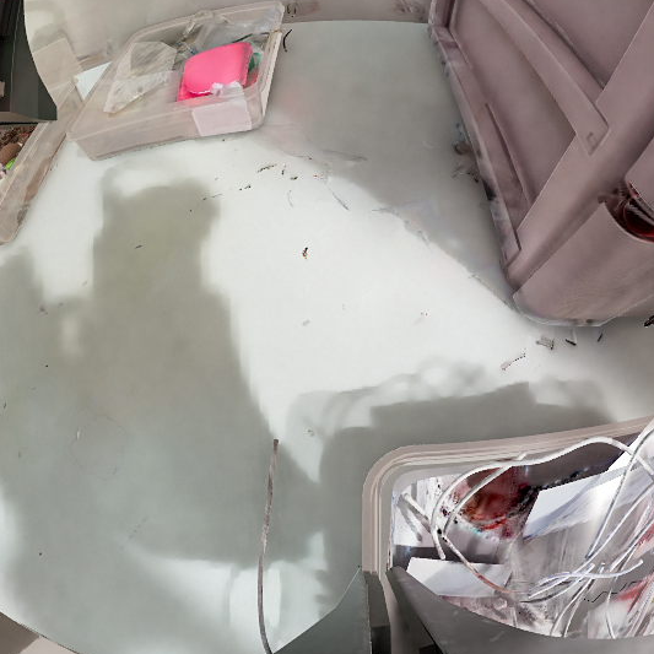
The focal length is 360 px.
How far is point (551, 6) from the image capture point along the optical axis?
94 millimetres

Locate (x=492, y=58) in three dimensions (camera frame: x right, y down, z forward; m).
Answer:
(0.104, -0.174, 0.169)

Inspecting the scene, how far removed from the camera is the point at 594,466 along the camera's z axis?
0.086 meters

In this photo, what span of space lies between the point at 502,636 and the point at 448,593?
6.1cm

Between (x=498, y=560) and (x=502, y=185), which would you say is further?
(x=502, y=185)

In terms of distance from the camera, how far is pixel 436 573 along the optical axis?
0.263 feet

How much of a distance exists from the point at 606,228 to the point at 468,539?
0.338 feet

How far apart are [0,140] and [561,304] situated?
44.0cm

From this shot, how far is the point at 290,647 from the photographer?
0.117 feet

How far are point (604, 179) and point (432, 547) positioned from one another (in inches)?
4.87

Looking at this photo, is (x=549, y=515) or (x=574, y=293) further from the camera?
(x=574, y=293)

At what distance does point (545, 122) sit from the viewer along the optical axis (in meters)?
0.130

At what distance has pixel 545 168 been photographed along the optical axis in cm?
13.9

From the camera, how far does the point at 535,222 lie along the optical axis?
0.416 ft

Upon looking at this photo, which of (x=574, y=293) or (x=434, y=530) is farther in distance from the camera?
(x=574, y=293)

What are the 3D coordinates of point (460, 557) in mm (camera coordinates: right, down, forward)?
(35, 63, 79)

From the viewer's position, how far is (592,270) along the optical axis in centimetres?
10.0
